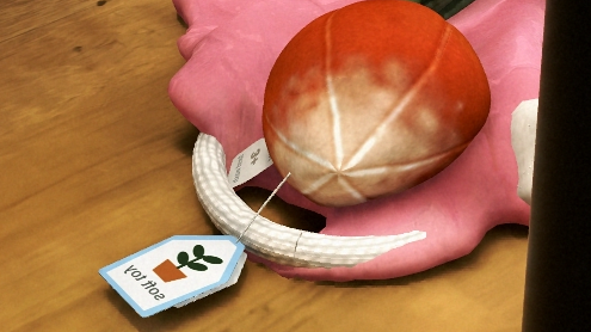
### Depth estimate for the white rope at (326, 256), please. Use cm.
42.2 cm

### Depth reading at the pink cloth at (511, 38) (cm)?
46.4 cm

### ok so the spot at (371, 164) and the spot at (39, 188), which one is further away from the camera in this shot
the spot at (39, 188)

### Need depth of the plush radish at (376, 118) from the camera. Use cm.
41.4 cm

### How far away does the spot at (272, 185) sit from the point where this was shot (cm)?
46.7 cm

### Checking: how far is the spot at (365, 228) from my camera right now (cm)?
42.9 cm

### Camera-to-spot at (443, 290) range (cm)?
42.1 cm

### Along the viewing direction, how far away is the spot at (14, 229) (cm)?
46.2 cm

